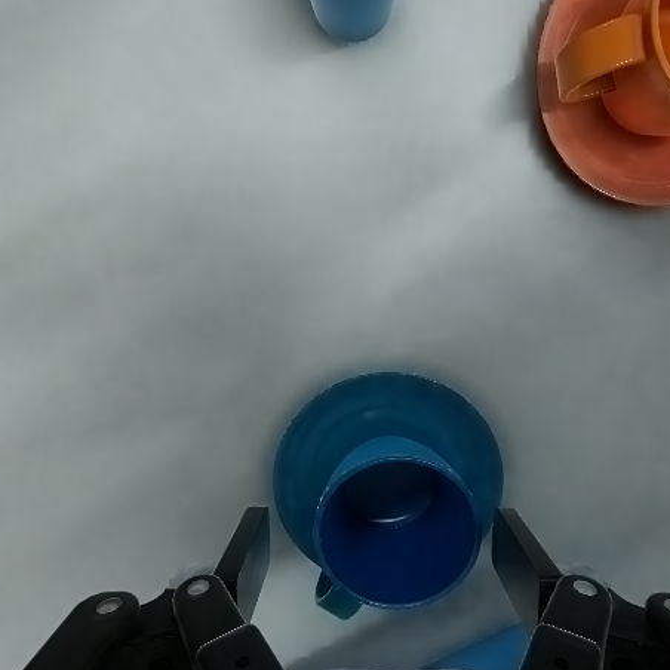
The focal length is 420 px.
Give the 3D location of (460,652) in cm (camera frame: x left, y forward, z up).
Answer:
(-6.1, 19.2, -15.3)

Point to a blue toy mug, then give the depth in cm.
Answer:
(405,534), 17.6 cm

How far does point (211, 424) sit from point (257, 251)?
0.256 feet

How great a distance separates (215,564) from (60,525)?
12.7 centimetres

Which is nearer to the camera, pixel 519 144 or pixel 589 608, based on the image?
pixel 589 608

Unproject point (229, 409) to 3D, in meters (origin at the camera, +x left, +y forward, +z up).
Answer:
(0.045, 0.187, -0.034)

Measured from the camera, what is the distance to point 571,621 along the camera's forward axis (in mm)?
85

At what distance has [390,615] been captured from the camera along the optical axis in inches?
7.67

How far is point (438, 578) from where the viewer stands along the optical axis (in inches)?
5.91

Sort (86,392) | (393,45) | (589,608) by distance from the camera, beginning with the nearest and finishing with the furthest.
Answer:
(589,608) < (393,45) < (86,392)

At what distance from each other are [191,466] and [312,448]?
2.19 inches

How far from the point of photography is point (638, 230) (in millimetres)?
167

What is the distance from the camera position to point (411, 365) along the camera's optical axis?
180 mm

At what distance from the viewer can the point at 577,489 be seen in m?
0.182

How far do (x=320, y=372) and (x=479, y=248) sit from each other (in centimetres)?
8.4

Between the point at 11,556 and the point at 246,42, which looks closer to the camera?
the point at 246,42

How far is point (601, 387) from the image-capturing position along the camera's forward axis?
0.577 ft

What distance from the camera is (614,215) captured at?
0.167 metres
